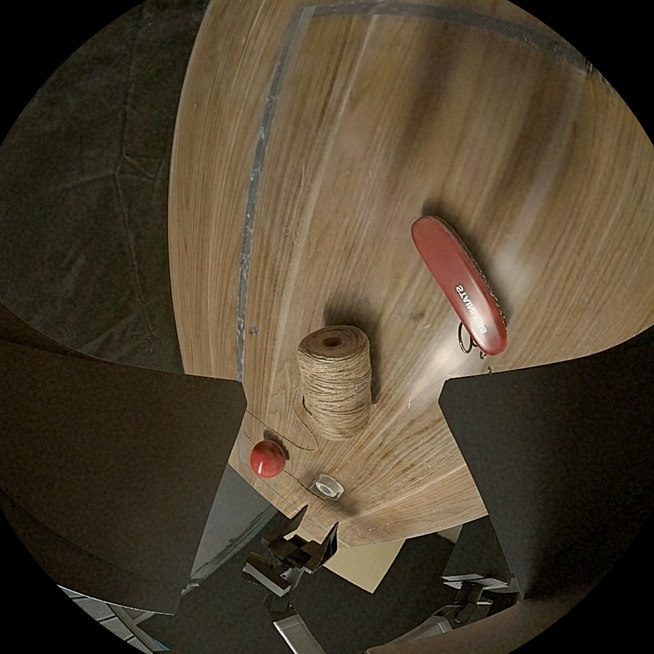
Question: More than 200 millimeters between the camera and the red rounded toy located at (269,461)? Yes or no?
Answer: Yes

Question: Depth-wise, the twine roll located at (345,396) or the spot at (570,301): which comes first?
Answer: The spot at (570,301)

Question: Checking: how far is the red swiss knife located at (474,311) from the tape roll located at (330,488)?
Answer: 414 millimeters

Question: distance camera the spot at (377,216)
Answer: 197 millimeters

